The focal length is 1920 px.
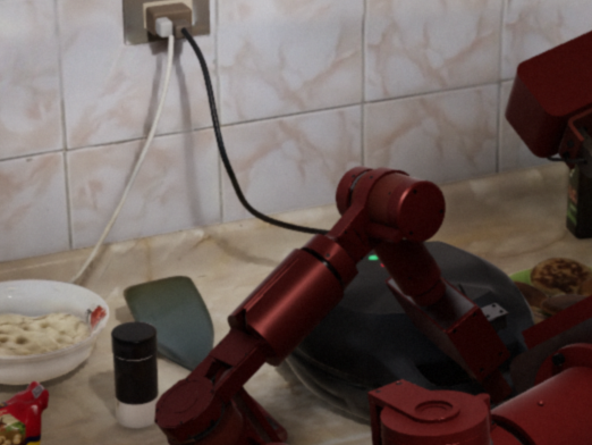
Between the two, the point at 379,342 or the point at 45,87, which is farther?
the point at 45,87

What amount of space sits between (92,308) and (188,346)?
0.123 meters

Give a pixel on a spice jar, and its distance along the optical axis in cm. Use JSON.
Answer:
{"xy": [134, 399], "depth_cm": 211.1}

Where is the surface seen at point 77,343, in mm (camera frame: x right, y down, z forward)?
(-246, 136, 2170)

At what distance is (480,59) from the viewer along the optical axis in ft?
8.413

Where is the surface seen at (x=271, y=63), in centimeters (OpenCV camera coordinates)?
(-3.1, -20.2, 243.9)

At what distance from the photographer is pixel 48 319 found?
7.524 feet

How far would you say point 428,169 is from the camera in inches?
102.22

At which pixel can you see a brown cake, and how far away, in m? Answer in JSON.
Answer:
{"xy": [548, 273], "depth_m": 2.433}

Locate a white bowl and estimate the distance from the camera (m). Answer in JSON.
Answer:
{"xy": [70, 300], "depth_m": 2.304}

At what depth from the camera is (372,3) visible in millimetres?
2466

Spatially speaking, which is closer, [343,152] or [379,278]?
[379,278]

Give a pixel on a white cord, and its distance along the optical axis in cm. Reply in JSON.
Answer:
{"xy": [161, 26], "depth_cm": 229.0}

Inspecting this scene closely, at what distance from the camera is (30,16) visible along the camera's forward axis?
2.285m

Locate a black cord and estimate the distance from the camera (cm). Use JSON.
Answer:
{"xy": [184, 32], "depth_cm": 229.0}

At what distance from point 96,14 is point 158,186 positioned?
0.813 ft

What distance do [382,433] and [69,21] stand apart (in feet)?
3.205

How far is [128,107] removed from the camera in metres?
2.382

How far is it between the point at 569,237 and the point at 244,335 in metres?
0.901

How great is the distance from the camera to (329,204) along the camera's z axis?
2.545 meters

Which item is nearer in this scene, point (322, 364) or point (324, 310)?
point (324, 310)

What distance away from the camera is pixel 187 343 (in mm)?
2281
